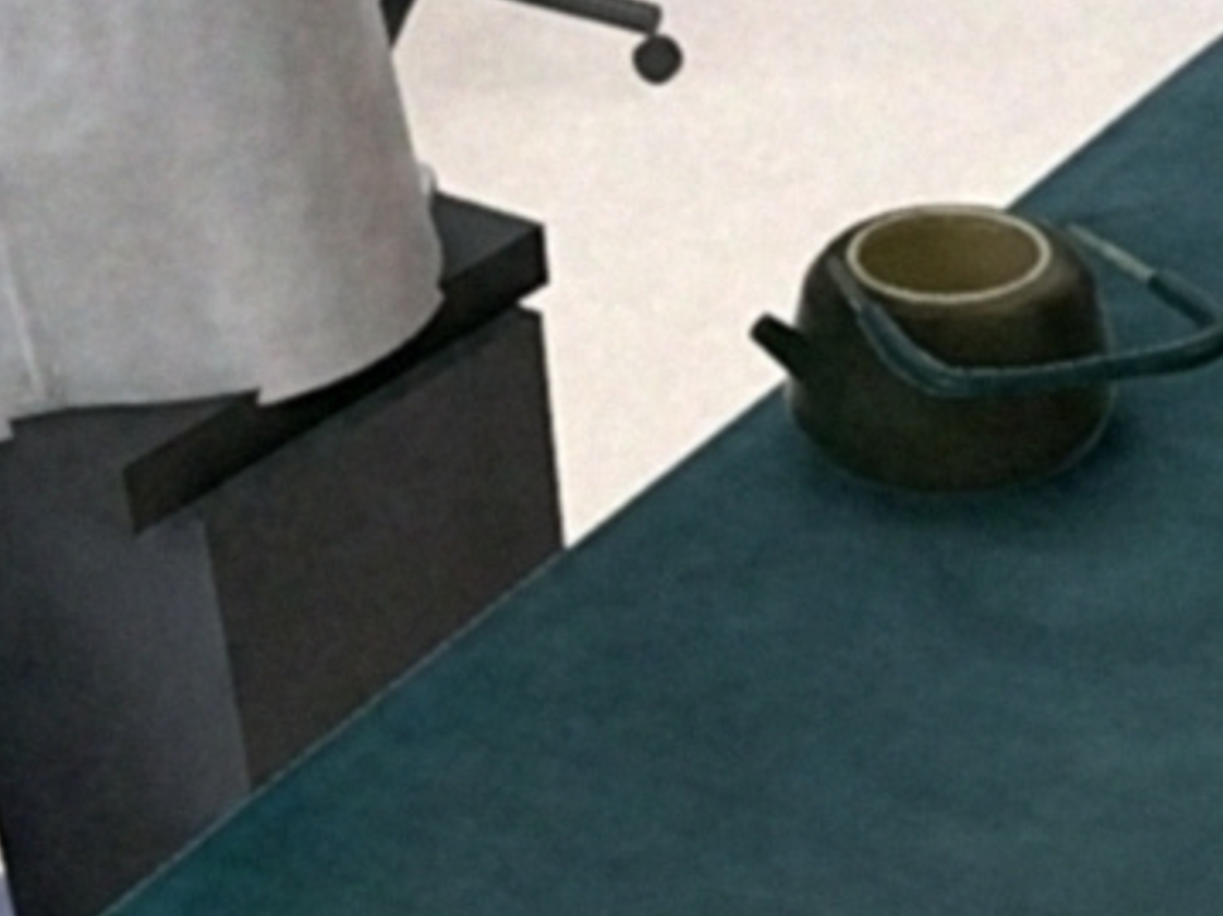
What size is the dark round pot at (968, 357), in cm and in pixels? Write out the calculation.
Actual size ≈ 9.8 cm
Opposite edges: (812, 447), (1106, 242)
Size in the image = sqrt((1106 - 812)^2 + (447 - 242)^2) = 358 px
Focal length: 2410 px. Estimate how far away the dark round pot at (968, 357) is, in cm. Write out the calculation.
Depth = focal length * actual size / size in the image = 2410 * 9.8 / 358 = 66.0 cm
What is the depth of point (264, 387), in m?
0.677
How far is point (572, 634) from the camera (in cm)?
60.2
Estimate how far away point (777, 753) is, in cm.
55.9
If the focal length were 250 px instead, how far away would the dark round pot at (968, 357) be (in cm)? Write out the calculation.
Depth = focal length * actual size / size in the image = 250 * 9.8 / 358 = 6.8 cm
